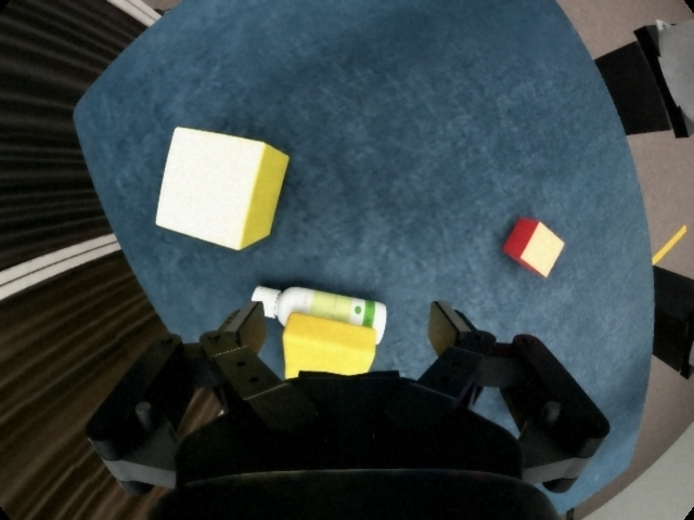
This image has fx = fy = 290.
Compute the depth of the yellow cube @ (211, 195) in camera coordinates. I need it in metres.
0.175 metres
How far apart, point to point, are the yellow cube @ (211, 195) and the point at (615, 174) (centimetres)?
40.6 centimetres
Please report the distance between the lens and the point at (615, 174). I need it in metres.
0.228 metres
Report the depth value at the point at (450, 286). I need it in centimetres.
26.1 centimetres
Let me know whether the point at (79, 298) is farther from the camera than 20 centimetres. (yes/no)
yes
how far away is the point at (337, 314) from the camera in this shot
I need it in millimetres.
231 millimetres
